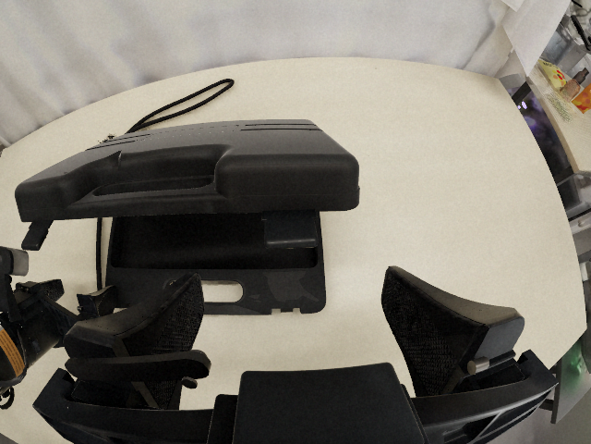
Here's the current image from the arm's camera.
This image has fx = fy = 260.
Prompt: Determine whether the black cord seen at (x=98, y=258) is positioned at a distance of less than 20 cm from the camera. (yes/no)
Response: no

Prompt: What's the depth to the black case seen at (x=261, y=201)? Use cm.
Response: 13.7 cm

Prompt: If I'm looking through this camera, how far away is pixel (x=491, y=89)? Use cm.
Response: 47.1 cm

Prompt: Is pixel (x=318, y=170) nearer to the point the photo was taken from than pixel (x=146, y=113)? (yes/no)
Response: yes

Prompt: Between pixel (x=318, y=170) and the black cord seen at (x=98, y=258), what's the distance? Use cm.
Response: 33.7 cm

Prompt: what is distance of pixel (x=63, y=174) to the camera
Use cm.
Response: 12.7 cm

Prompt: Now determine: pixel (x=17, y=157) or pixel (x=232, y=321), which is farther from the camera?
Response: pixel (x=17, y=157)

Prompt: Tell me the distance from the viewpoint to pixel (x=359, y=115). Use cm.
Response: 39.3 cm

